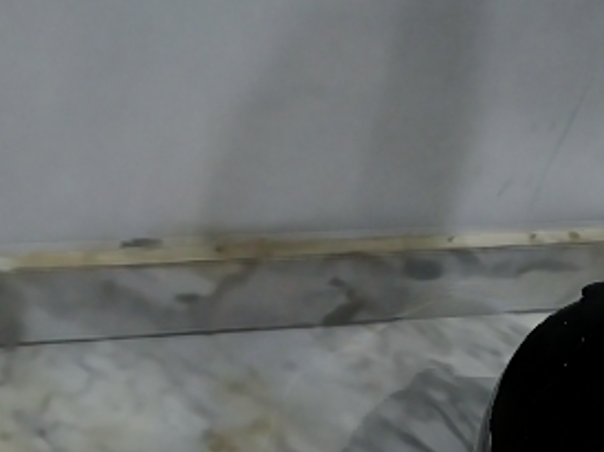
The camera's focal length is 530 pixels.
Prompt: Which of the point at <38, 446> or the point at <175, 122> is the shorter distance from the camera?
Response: the point at <175, 122>

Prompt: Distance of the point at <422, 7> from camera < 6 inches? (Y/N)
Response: N

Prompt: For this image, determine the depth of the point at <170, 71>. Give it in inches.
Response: 14.9 inches

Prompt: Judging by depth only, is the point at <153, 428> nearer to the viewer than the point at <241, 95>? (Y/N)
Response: N

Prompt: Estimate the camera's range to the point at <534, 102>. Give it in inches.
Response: 16.9 inches

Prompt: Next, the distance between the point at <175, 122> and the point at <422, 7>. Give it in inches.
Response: 7.7 inches

